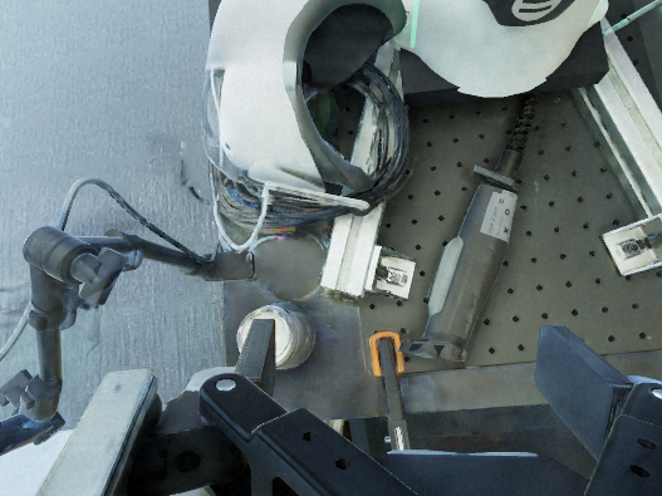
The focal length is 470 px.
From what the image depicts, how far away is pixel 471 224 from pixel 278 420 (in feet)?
1.173

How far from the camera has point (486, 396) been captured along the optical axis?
17.38 inches

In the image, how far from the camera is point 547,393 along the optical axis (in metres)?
0.150

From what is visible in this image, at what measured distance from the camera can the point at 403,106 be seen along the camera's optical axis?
1.407ft

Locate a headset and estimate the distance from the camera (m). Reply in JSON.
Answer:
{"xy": [280, 62], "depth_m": 0.342}

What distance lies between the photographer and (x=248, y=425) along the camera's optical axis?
9.4 cm

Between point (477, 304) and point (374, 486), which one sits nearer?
point (374, 486)

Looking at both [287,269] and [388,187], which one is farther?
[287,269]

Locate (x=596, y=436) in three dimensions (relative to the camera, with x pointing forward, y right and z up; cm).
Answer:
(12.4, 6.8, -4.8)

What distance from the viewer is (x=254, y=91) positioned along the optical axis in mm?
338

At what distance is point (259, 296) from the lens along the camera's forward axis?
0.481 m

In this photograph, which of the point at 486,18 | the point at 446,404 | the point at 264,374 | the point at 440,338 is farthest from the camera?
the point at 446,404

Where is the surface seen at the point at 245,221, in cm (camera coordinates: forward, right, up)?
(47.8, -8.7, 2.7)

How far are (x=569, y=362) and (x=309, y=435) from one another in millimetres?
86

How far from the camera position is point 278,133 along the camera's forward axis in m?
0.340

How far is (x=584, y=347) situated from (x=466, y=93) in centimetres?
32.3

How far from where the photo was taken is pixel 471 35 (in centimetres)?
35.3

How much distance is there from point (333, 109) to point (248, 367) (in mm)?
371
